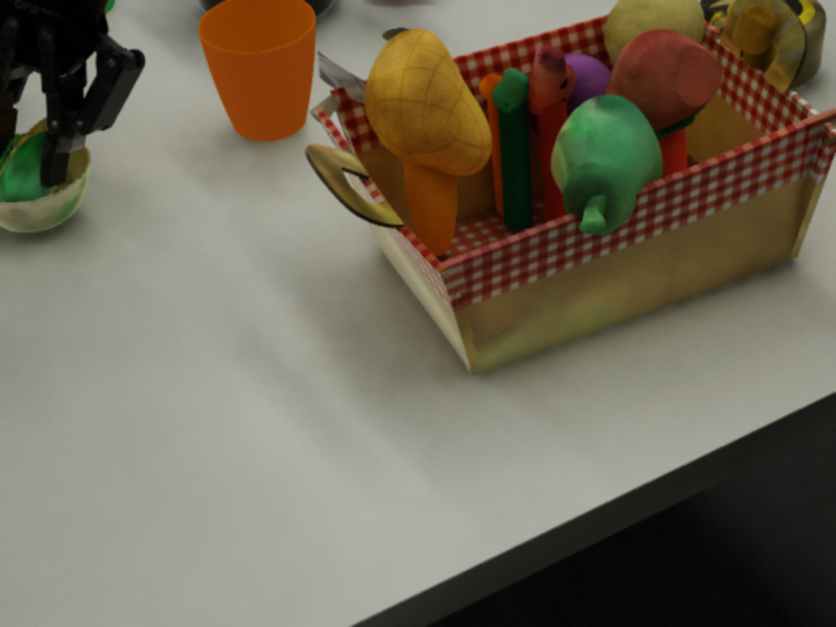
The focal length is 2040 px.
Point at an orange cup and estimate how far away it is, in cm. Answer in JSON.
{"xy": [255, 37], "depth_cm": 139.2}
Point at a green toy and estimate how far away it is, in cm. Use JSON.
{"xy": [514, 171], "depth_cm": 124.3}
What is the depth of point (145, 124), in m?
1.408
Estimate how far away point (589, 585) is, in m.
2.082
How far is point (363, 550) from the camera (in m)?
1.072
